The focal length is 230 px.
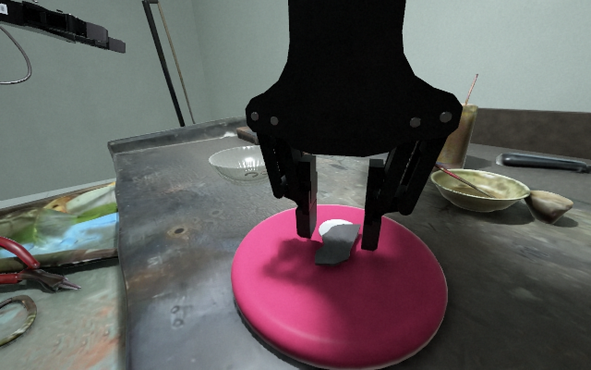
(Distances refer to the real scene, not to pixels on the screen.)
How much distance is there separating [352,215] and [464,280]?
0.078 meters

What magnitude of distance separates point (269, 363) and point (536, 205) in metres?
0.222

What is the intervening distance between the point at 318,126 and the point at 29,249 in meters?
0.437

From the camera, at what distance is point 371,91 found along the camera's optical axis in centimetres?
9.0

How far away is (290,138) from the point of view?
108 millimetres

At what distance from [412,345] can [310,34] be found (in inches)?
5.10

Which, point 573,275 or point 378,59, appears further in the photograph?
point 573,275

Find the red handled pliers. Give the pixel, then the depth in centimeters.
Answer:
[58,280], 24.6 centimeters

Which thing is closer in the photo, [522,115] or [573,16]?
[522,115]

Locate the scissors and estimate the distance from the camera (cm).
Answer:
(30, 314), 21.6 cm

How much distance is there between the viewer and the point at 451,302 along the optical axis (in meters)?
0.117

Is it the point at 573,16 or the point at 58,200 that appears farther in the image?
the point at 573,16

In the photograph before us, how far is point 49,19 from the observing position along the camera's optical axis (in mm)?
276

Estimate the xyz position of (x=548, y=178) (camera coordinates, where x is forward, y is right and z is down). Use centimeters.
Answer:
(25.7, 28.7, -0.8)

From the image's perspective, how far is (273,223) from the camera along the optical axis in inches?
6.79

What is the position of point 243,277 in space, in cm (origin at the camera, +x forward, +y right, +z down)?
(12.3, -2.8, 5.0)

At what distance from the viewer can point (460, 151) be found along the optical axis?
26.9 centimetres

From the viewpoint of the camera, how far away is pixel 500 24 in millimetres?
606

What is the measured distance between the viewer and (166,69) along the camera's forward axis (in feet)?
1.448
